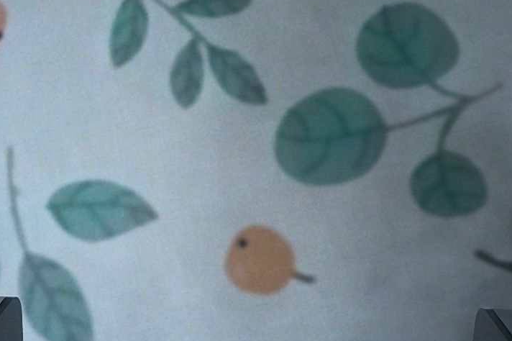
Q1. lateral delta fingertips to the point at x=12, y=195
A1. Probably 7.7 cm to the left.

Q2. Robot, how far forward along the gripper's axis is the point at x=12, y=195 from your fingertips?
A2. Around 10.5 cm forward.

